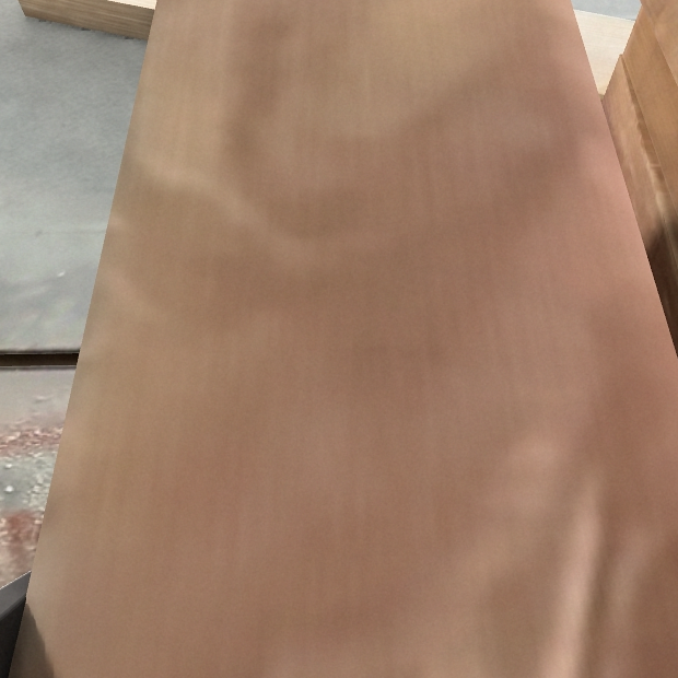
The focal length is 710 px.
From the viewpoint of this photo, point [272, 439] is 3.6 inches away.
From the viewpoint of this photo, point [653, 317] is 4.0 inches away.
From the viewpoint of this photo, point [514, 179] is 4.6 inches away.
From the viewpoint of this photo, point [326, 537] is 3.4 inches away.
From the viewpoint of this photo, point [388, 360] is 3.9 inches away.
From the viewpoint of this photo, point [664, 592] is 3.2 inches away.
